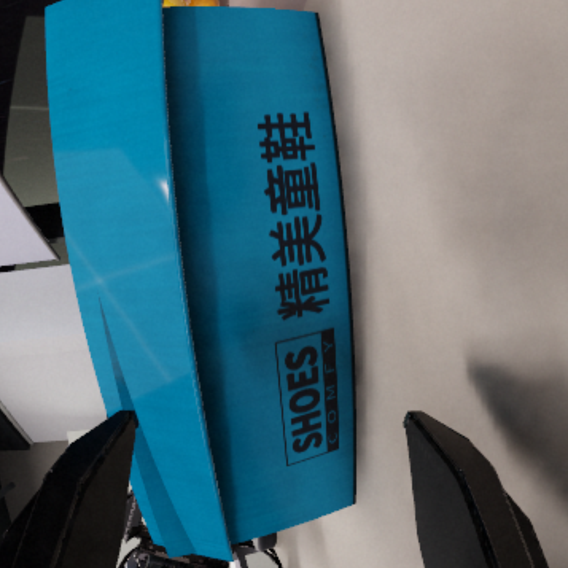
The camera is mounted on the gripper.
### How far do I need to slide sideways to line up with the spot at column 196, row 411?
23 mm left

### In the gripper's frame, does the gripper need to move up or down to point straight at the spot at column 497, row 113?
up

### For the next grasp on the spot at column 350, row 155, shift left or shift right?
right

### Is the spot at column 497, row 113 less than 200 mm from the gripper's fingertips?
yes

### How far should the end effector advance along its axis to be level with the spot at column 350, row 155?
80 mm

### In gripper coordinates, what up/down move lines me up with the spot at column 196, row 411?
27 mm down

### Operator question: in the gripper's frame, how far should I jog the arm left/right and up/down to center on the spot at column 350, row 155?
33 mm right / 50 mm up

